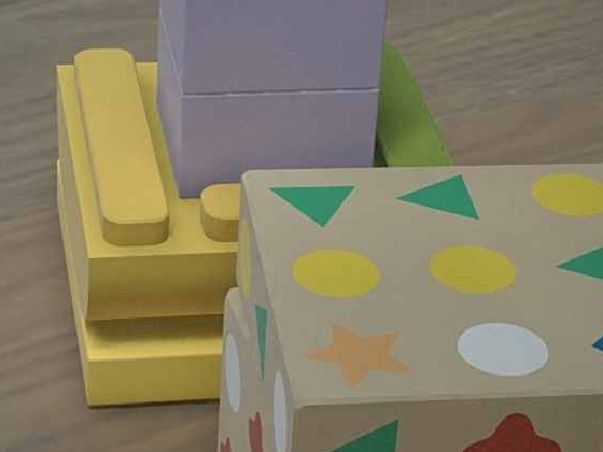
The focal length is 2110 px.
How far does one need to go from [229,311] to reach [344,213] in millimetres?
26

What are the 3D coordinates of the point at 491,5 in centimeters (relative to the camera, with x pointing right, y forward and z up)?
(4.3, 48.4, 5.0)

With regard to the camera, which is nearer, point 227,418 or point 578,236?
point 578,236

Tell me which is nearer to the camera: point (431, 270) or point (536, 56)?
point (431, 270)

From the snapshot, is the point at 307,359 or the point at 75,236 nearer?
the point at 307,359

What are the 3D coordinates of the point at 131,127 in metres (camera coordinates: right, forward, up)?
(-0.029, 0.356, 0.017)

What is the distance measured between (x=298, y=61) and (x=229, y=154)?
20mm

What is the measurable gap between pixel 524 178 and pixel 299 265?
0.138ft

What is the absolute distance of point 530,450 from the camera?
0.265 m

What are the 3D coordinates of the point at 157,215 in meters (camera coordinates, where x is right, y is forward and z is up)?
(-0.023, 0.332, 0.002)

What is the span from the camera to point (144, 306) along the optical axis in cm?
33.8

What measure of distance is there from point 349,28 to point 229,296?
2.05 inches

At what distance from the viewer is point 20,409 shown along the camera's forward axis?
0.344m

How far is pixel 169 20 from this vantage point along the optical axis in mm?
348

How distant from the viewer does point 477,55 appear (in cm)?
46.2

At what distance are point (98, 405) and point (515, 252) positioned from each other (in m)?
0.088

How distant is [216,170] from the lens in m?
0.344

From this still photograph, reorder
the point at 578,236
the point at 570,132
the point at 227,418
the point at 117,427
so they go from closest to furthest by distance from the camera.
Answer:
the point at 578,236 → the point at 227,418 → the point at 117,427 → the point at 570,132

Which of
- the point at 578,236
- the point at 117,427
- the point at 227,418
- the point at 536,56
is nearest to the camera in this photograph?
the point at 578,236

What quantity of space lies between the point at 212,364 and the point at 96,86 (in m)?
0.056

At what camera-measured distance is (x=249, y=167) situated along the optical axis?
345 millimetres

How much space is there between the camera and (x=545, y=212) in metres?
0.297

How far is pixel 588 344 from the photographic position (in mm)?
270
